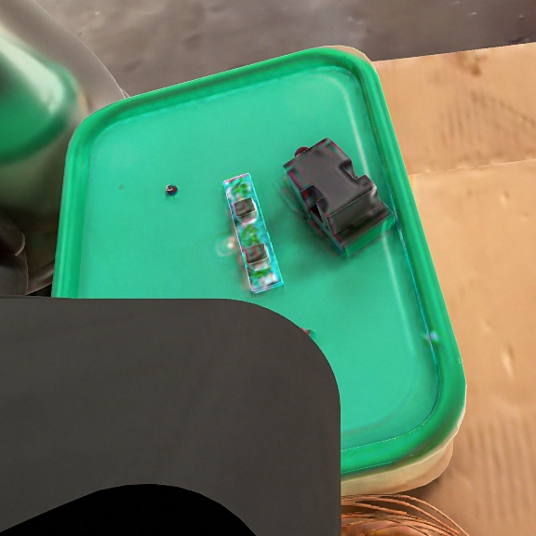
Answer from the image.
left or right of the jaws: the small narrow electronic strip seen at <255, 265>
Left.

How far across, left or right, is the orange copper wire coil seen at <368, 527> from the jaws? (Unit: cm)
Roughly 1.1 centimetres to the right for the orange copper wire coil seen at <368, 527>.

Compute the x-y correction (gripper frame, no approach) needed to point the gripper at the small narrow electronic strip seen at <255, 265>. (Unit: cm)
In gripper coordinates, pointing the fingers straight at the small narrow electronic strip seen at <255, 265> calls for a shift of 3.1 centimetres to the left and 2.1 centimetres down.

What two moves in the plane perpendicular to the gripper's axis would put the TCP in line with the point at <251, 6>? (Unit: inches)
The in-plane displacement from the gripper axis to the point at <251, 6> amounts to 2.6 inches to the left and 3.8 inches up.

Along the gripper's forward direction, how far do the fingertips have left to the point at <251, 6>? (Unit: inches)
Close to 14.7 inches.

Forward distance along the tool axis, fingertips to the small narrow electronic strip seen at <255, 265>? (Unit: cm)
Estimated 11.3 centimetres.

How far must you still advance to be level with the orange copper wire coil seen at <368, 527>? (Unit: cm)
8.3 centimetres forward.

